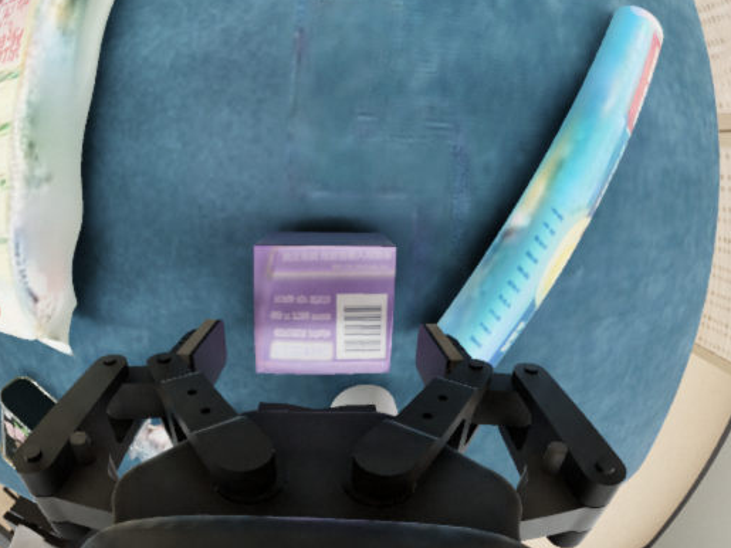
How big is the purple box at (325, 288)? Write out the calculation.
Physical size ~ 7.2 cm
Endpoints: (325, 233), (325, 373)
Size in pixels = 373 - 233 = 140 px
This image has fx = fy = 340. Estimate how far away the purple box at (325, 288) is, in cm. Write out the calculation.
Depth = focal length * physical size / size in pixels = 340 * 7.2 / 140 = 17.5 cm
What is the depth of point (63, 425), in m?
0.055
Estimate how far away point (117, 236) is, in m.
0.191
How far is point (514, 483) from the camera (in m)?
0.258
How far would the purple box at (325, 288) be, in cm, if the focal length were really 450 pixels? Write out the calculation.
Depth = focal length * physical size / size in pixels = 450 * 7.2 / 140 = 23.1 cm
